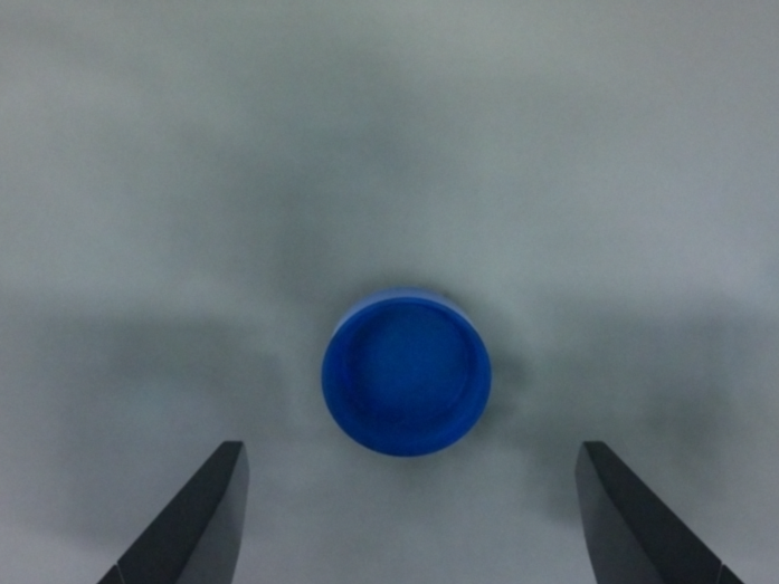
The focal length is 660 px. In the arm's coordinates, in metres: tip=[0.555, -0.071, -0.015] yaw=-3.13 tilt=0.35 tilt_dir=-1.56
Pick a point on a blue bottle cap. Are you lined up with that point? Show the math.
Blue bottle cap: at (434, 391)
Spot straight below the gripper: (408, 395)
Gap right in the picture ~ 0.006 m
Gap up in the picture ~ 0.001 m
Picture right, in the arm's axes = (cos(yaw), sin(yaw)) = (cos(-3.13), sin(-3.13)) = (-1.000, -0.012)
Picture up, in the arm's axes = (-sin(yaw), cos(yaw)) = (0.012, -1.000)
Move = gap right * picture right + gap up * picture up = 0.006 * (-1.000, -0.012) + 0.001 * (0.012, -1.000) = (-0.006, -0.001) m
Target = tip + move = (0.555, -0.071) + (-0.006, -0.001) = (0.549, -0.072) m
Distance to move = sqrt((-0.006)**2 + (-0.001)**2) = 0.006 m
Lined up (within 0.02 m)? 0.006 < 0.02, so yes
